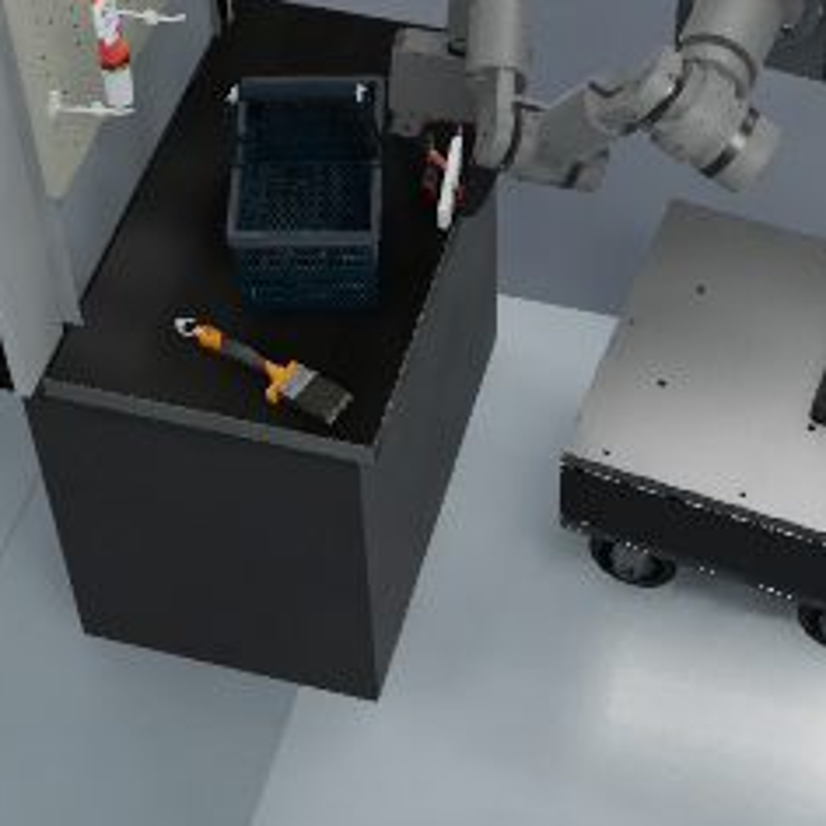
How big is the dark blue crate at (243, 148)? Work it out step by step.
True size ≈ 32.0 cm
Edges: (308, 77), (308, 308)
Apparent size = 308 - 77 = 231 px
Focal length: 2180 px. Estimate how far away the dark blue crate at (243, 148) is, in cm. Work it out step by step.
Depth = focal length * true size / apparent size = 2180 * 32.0 / 231 = 302.0 cm
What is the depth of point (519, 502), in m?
3.480
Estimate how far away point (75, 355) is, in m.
2.836
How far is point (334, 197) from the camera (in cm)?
302.3
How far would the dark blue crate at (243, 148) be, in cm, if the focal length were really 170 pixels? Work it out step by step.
Depth = focal length * true size / apparent size = 170 * 32.0 / 231 = 23.5 cm
